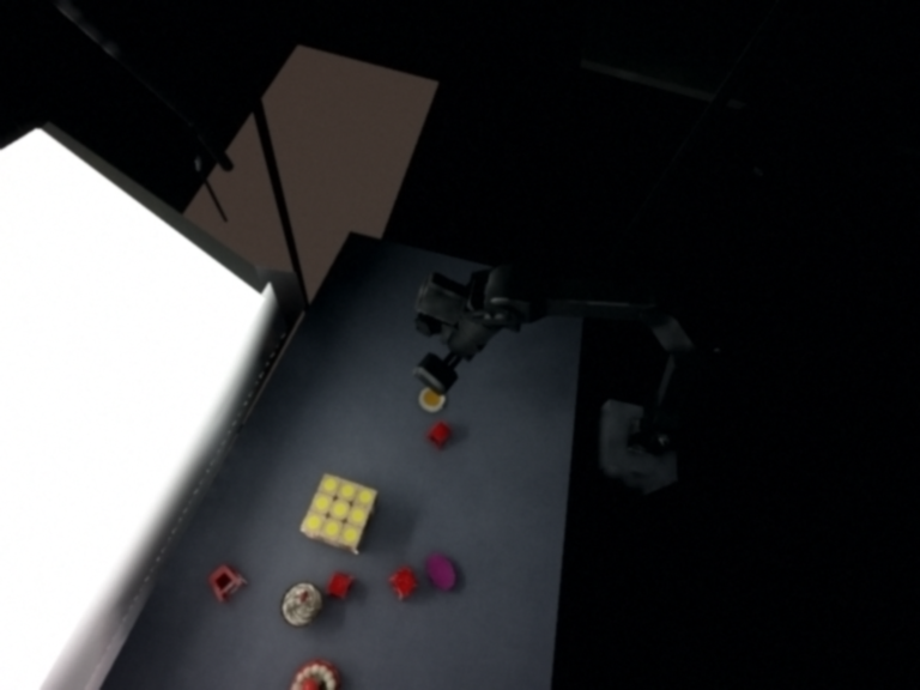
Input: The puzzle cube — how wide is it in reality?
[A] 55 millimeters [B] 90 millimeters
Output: B
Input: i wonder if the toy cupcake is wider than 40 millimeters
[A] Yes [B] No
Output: A
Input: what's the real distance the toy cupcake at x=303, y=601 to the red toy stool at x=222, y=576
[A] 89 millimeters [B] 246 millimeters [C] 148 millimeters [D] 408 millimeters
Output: C
